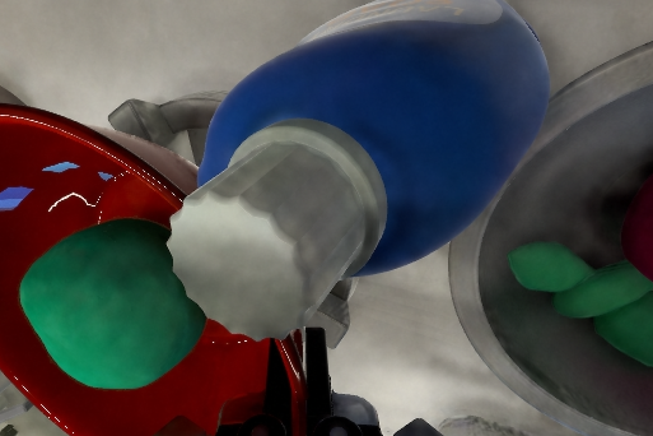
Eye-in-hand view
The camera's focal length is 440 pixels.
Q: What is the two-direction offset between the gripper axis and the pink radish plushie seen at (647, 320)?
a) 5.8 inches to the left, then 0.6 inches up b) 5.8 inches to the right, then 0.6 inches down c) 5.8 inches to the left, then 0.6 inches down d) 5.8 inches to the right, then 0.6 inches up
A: b
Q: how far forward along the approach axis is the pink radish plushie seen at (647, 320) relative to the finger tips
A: 1.4 inches
